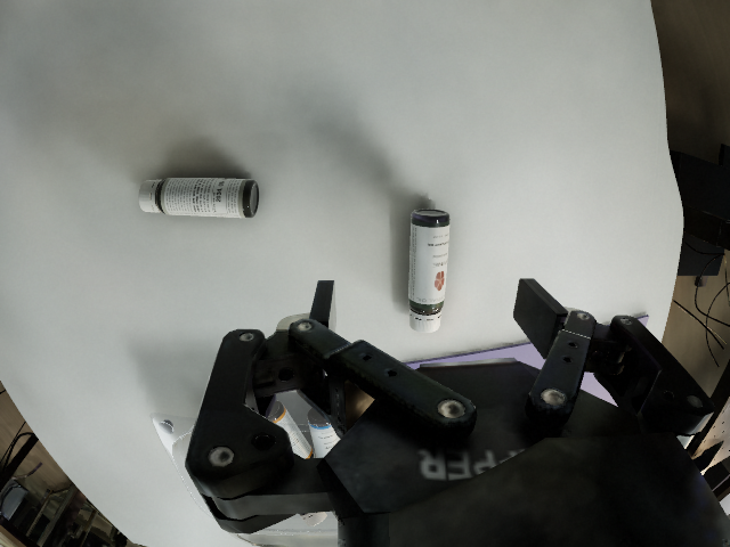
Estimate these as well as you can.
What's the spatial distance between the point at 536,357 and the point at 30,99? (Unit: centimetres) Reply in plain English.
Answer:
Around 47.5 cm, point to point.
please estimate depth for the point at 459,74
(Unit: centimetres) Reply in plain English.
Answer:
Depth: 19.0 cm.
40 cm — is the point at 330,137 closer than that to the camera?
Answer:
yes
